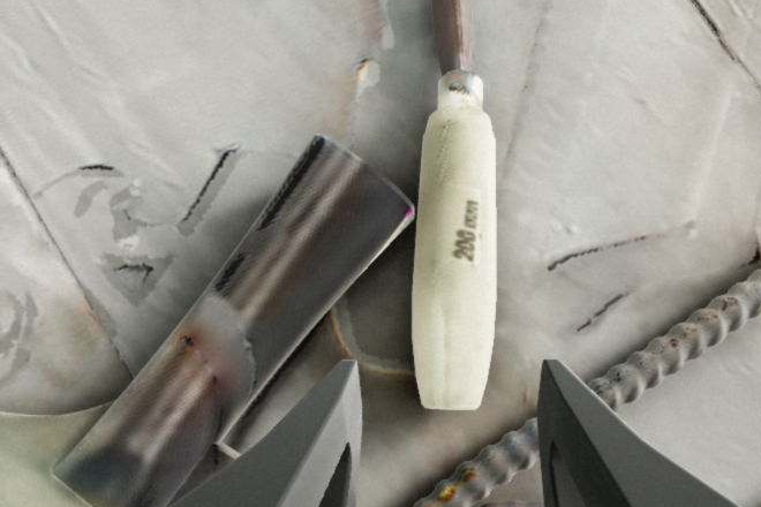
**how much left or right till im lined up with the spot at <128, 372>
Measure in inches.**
That's 3.5 inches left.

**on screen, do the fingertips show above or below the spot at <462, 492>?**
The fingertips appear above the spot at <462, 492> in the picture.

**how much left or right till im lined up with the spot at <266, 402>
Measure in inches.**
That's 2.0 inches left.

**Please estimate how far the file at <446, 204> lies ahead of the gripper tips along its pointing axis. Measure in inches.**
Roughly 2.5 inches.

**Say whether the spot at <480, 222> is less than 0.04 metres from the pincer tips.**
No.

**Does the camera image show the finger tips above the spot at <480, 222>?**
No.

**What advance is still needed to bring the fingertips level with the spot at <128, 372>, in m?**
0.047 metres from the fingertips.

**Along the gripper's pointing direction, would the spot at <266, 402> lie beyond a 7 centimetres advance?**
No.

